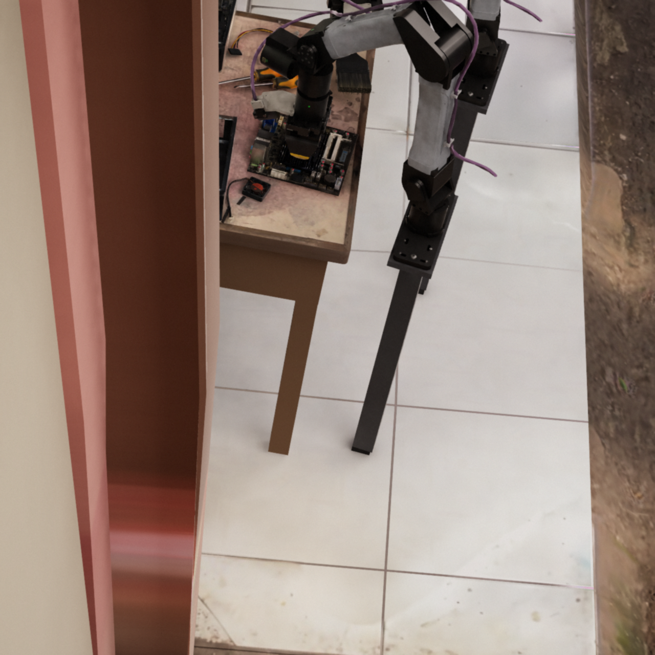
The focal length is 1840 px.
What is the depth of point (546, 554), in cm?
357.2
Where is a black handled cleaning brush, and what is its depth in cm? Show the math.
Position in the image: (351, 71)
Edge pixels: (336, 76), (369, 73)
Size in pixels = √((369 - 336)² + (76 - 73)²) = 33 px
Actual size ≈ 6.4 cm
Depth = focal length · actual size / size in pixels = 1840 · 6.4 / 33 = 356.8 cm
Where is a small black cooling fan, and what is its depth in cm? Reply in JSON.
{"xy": [250, 192], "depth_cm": 324.7}
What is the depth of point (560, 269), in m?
4.08
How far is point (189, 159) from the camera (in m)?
2.28
